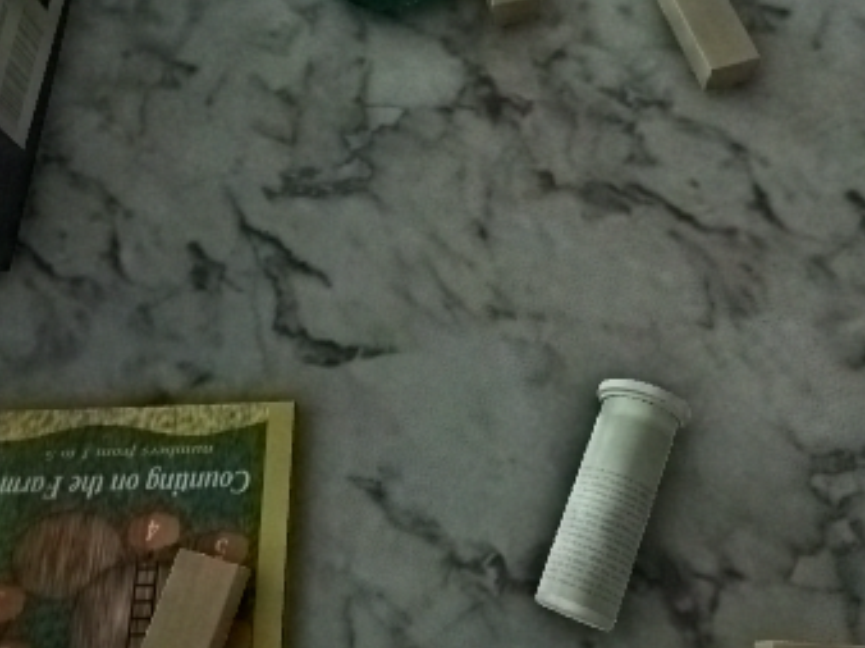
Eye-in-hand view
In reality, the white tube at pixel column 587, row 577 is 1.1 inches wide.
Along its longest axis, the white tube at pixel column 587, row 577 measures 3.1 inches.
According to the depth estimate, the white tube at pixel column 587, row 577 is 10.1 inches from the camera.
